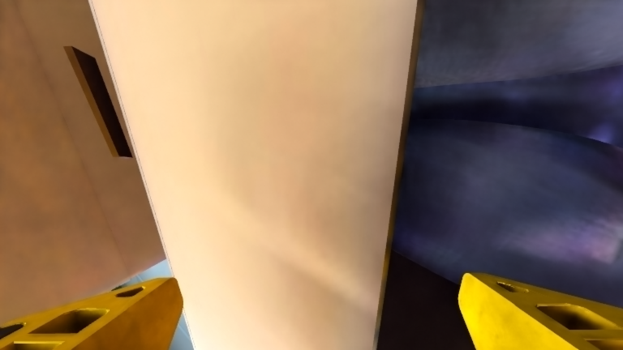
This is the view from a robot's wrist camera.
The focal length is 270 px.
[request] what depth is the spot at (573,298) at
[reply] It's 6.9 centimetres away.
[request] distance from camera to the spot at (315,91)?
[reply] Roughly 7.5 centimetres.
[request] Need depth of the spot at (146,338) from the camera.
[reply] The depth is 7.7 centimetres.
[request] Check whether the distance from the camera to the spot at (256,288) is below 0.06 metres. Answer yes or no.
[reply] no
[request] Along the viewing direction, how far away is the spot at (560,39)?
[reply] I'd estimate 18.3 centimetres.
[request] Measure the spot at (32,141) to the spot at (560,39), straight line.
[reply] Roughly 46.6 centimetres.
